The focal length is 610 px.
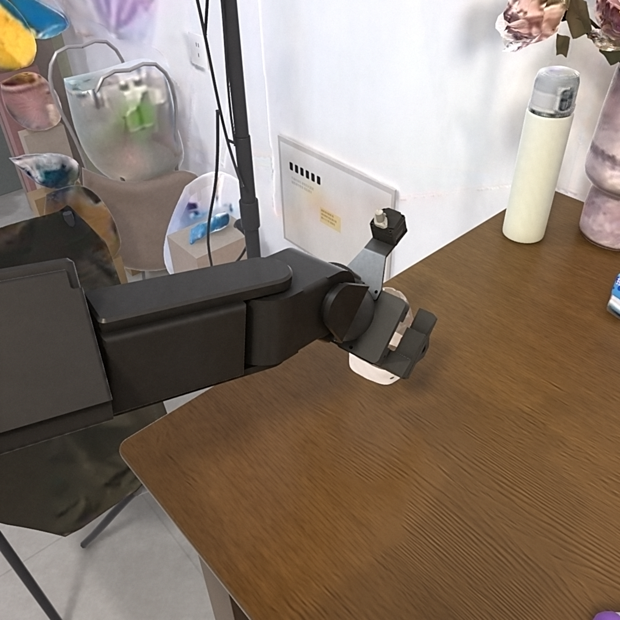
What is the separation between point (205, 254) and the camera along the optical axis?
1.58m

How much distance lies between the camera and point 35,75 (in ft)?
6.65

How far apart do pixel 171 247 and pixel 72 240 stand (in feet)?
1.50

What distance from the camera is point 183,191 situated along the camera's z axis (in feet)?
5.74

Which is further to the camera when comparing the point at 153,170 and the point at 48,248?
the point at 153,170

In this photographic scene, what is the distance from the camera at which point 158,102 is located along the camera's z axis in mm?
1828

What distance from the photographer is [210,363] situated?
1.425 ft

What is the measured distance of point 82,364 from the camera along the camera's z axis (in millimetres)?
367

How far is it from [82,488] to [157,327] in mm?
717

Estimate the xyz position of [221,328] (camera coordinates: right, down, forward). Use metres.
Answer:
(-0.062, 0.013, 0.424)

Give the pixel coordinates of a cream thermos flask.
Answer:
(523, 201)

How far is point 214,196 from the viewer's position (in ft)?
3.90

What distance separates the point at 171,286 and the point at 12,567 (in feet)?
2.84

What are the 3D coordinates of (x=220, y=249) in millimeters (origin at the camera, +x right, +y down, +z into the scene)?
(-235, -158, 1606)

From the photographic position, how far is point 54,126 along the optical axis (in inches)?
84.66

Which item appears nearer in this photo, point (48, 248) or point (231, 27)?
point (231, 27)

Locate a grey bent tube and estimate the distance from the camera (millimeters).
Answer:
(50, 69), 1912 millimeters

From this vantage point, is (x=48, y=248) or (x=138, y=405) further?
(x=48, y=248)

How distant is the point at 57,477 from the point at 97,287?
1.306ft

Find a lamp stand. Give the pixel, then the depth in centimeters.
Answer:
(232,63), 101.3 centimeters
